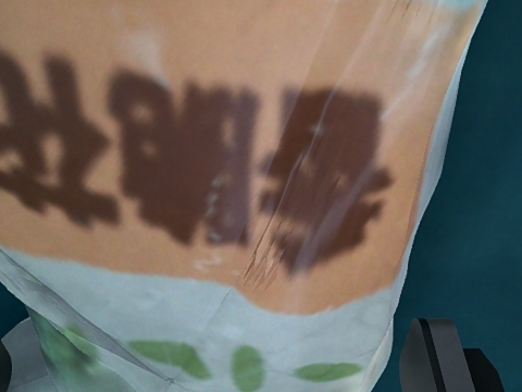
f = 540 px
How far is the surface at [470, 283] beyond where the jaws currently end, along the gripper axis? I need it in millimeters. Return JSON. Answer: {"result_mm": 13}
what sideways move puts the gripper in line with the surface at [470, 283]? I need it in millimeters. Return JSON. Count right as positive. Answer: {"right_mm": 63}
